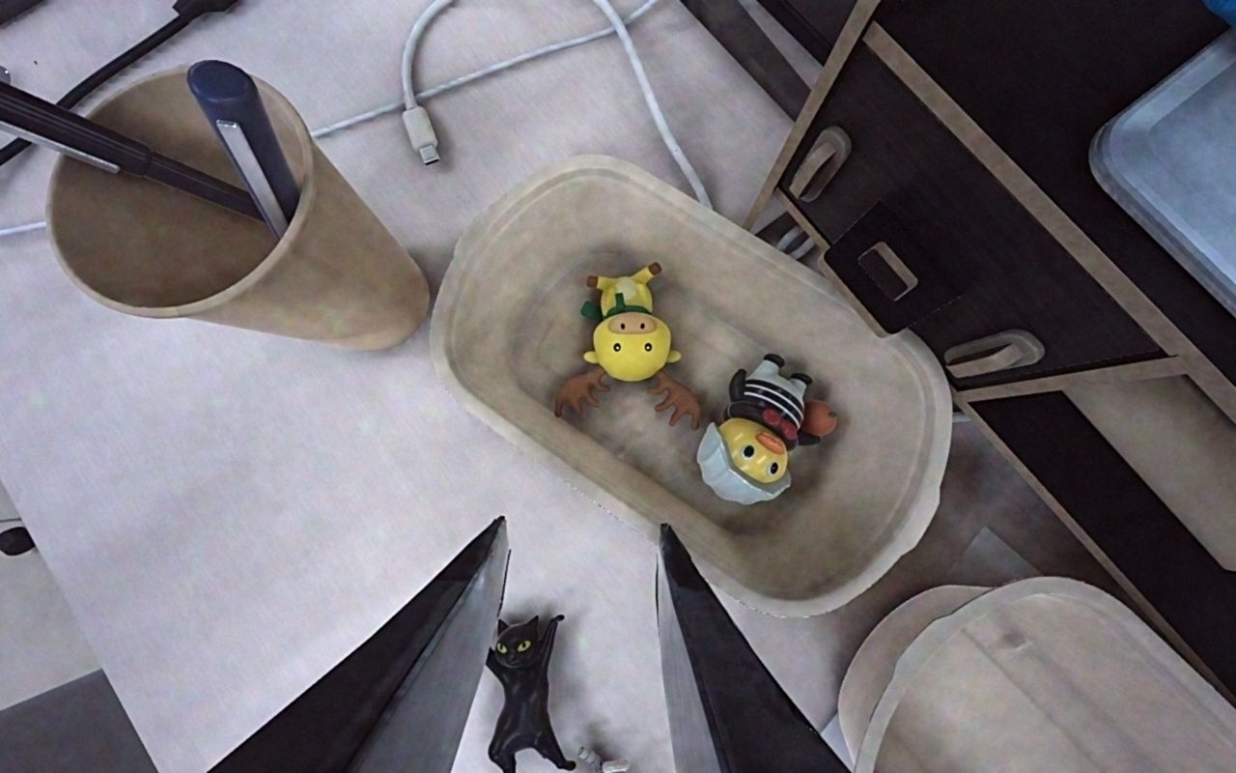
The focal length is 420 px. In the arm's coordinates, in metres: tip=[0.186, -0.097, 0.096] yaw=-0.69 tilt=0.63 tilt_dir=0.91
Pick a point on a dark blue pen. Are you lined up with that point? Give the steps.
Dark blue pen: at (211, 81)
Going straight down, the gripper lands at: (603, 496)
Offset right in the image ≈ -0.072 m
Offset up in the image ≈ 0.092 m
Image right, in the arm's axes = (cos(yaw), sin(yaw)) = (cos(-0.69), sin(-0.69)) = (0.771, -0.637)
Image up, in the arm's axes = (-sin(yaw), cos(yaw)) = (0.637, 0.771)
Move = offset right · image right + offset up · image up = -0.072 · (0.771, -0.637) + 0.092 · (0.637, 0.771) = (0.003, 0.117) m
Goal = tip + move = (0.186, -0.097) + (0.003, 0.117) = (0.189, 0.020) m
Distance to move = √(0.003² + 0.117²) = 0.117 m
Lined up (within 0.02 m)? 0.117 ≥ 0.02, so no
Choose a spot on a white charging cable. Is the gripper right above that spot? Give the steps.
White charging cable: at (417, 121)
Going straight down, the gripper lands at: (603, 496)
Offset right in the image ≈ -0.099 m
Offset up in the image ≈ 0.183 m
Image right, in the arm's axes = (cos(yaw), sin(yaw)) = (cos(-0.69), sin(-0.69)) = (0.771, -0.637)
Image up, in the arm's axes = (-sin(yaw), cos(yaw)) = (0.637, 0.771)
Move = offset right · image right + offset up · image up = -0.099 · (0.771, -0.637) + 0.183 · (0.637, 0.771) = (0.040, 0.204) m
Goal = tip + move = (0.186, -0.097) + (0.040, 0.204) = (0.226, 0.107) m
Distance to move = √(0.040² + 0.204²) = 0.208 m
Lined up (within 0.02 m)? 0.208 ≥ 0.02, so no
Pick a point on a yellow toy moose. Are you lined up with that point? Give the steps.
Yellow toy moose: at (624, 312)
Going straight down, the gripper lands at: (603, 496)
Offset right in the image ≈ 0.008 m
Offset up in the image ≈ 0.079 m
Image right, in the arm's axes = (cos(yaw), sin(yaw)) = (cos(-0.69), sin(-0.69)) = (0.771, -0.637)
Image up, in the arm's axes = (-sin(yaw), cos(yaw)) = (0.637, 0.771)
Move = offset right · image right + offset up · image up = 0.008 · (0.771, -0.637) + 0.079 · (0.637, 0.771) = (0.056, 0.056) m
Goal = tip + move = (0.186, -0.097) + (0.056, 0.056) = (0.242, -0.041) m
Distance to move = √(0.056² + 0.056²) = 0.079 m
Lined up (within 0.02 m)? 0.079 ≥ 0.02, so no
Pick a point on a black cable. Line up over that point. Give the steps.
Black cable: at (146, 47)
Going straight down, the gripper lands at: (603, 496)
Offset right in the image ≈ -0.257 m
Offset up in the image ≈ 0.231 m
Image right, in the arm's axes = (cos(yaw), sin(yaw)) = (cos(-0.69), sin(-0.69)) = (0.771, -0.637)
Image up, in the arm's axes = (-sin(yaw), cos(yaw)) = (0.637, 0.771)
Move = offset right · image right + offset up · image up = -0.257 · (0.771, -0.637) + 0.231 · (0.637, 0.771) = (-0.051, 0.342) m
Goal = tip + move = (0.186, -0.097) + (-0.051, 0.342) = (0.135, 0.245) m
Distance to move = √((-0.051)² + 0.342²) = 0.346 m
Lined up already (within 0.02 m)? 0.346 ≥ 0.02, so no
